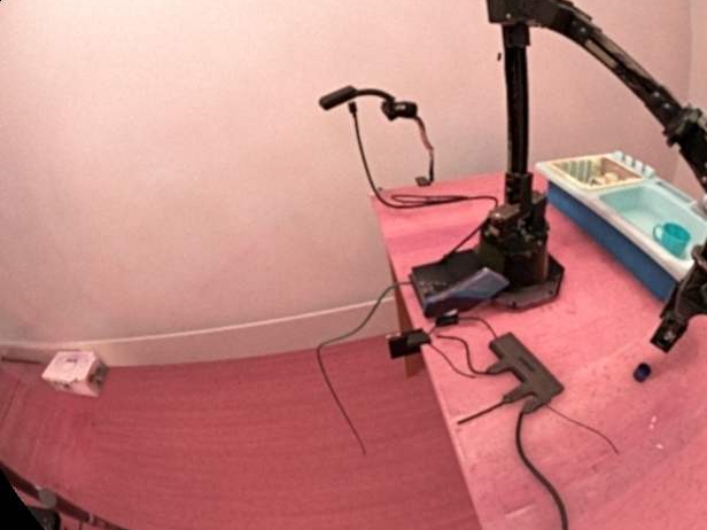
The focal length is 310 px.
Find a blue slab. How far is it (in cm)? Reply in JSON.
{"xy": [449, 297], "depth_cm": 35.3}
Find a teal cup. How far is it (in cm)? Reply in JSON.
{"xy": [677, 234], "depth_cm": 38.9}
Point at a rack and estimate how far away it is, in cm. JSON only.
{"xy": [614, 178], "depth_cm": 55.9}
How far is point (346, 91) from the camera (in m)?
0.564
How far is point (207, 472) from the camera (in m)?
0.773
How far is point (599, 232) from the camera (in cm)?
47.4
